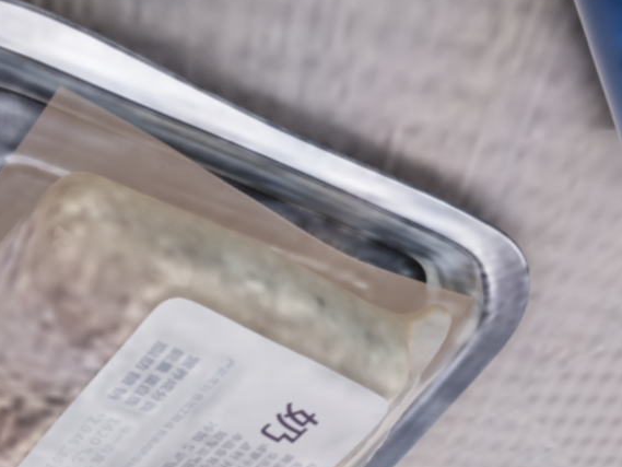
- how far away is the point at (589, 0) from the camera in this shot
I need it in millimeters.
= 131
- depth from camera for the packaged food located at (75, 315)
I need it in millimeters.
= 129
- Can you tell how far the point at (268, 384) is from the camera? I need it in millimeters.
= 148
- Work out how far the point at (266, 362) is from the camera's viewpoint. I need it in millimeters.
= 145
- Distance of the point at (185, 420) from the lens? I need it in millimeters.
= 150
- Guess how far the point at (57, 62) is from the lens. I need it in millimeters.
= 127
